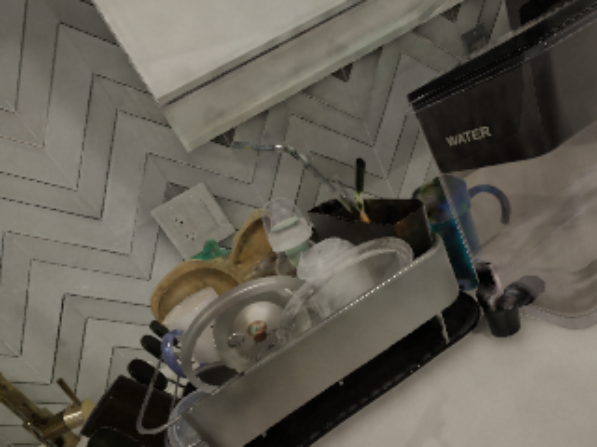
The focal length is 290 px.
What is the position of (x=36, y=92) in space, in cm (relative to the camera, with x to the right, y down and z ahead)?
(-46.0, -21.3, 56.7)

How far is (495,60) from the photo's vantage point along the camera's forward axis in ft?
0.724

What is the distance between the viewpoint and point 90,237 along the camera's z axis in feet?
1.937

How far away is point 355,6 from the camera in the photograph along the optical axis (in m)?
0.395

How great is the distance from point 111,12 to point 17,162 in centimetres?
43.1

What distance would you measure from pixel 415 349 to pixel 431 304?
0.083 meters

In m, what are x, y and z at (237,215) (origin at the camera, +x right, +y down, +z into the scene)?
(-0.135, -0.002, 0.663)

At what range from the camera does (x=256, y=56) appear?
36.9 centimetres

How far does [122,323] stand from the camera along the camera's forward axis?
1.994ft

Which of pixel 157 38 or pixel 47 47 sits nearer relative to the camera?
pixel 157 38

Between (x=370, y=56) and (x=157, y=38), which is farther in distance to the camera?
(x=370, y=56)

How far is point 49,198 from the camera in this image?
22.53 inches

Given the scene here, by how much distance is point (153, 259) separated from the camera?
0.621 meters

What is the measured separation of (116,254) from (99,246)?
33 mm

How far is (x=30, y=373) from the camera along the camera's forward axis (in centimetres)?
56.5

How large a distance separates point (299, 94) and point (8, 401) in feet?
2.657

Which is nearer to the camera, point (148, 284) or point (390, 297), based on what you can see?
point (390, 297)
